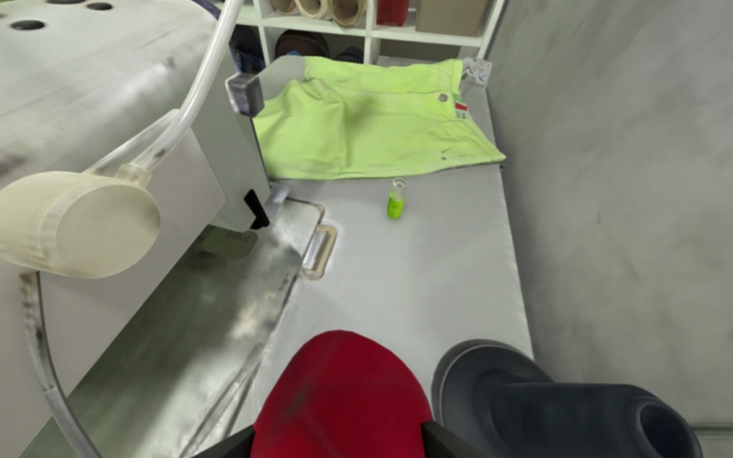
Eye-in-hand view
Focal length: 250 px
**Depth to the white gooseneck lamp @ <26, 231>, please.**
0.066m.

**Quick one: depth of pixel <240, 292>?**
0.262m.

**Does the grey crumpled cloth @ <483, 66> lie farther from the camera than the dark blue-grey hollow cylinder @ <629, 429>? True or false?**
True.

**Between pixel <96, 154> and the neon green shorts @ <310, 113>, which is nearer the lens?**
Pixel <96, 154>.

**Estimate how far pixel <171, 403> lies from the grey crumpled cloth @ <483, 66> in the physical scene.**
0.818m.

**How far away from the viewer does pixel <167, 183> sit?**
0.129m.

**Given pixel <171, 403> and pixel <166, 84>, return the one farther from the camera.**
Pixel <171, 403>.

